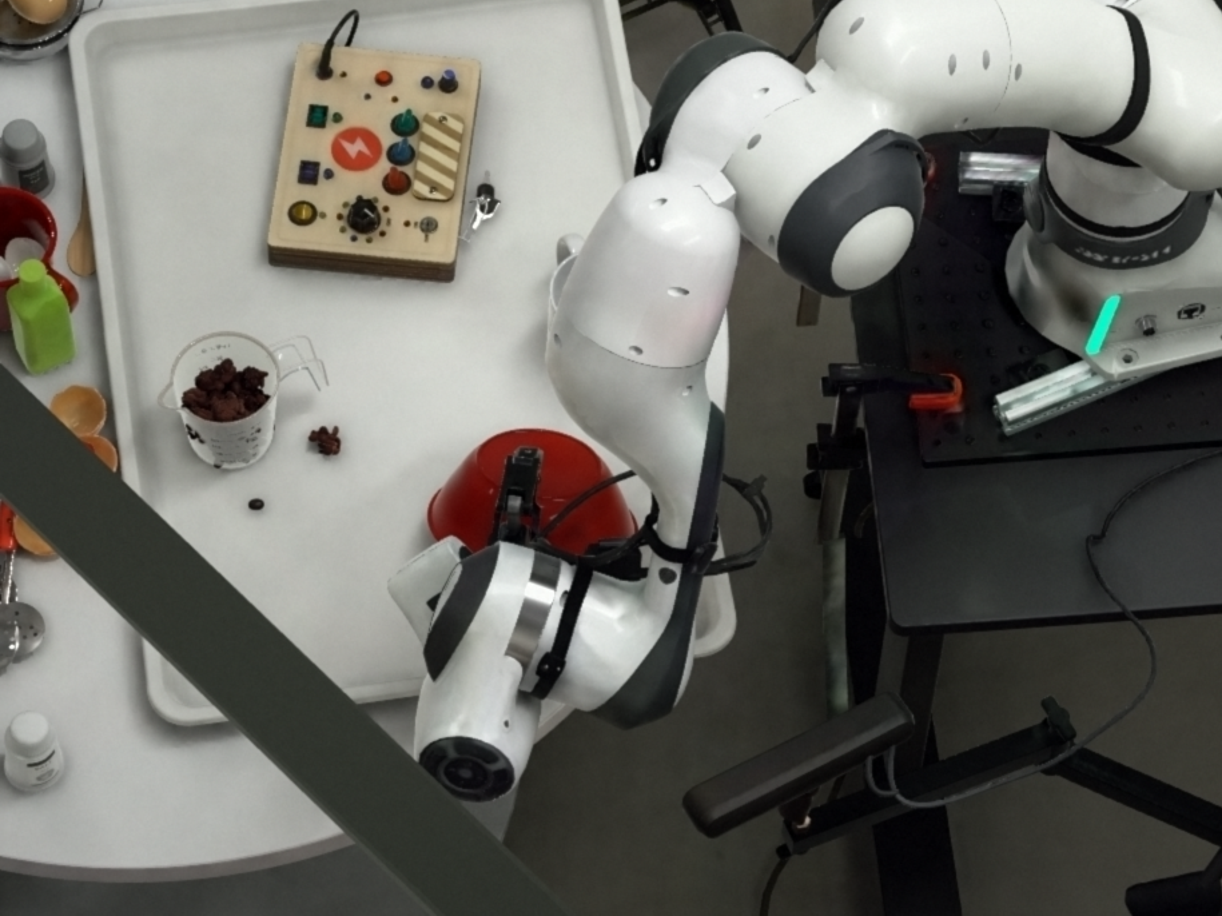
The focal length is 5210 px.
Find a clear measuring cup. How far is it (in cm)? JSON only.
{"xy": [222, 345], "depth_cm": 403.9}
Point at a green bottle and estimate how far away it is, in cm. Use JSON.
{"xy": [47, 329], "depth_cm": 405.2}
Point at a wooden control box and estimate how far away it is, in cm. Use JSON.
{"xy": [417, 123], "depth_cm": 419.9}
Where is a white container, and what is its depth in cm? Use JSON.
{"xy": [32, 732], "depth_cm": 386.4}
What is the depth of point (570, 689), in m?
3.667
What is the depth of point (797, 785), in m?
3.612
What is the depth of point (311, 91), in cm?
421.0
